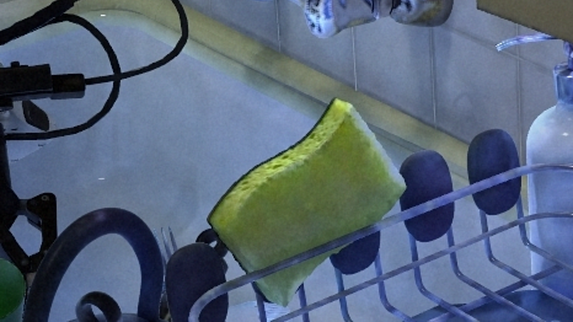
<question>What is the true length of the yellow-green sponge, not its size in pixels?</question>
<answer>about 0.12 m</answer>
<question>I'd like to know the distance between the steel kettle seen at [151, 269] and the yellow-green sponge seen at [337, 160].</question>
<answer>about 0.31 m</answer>
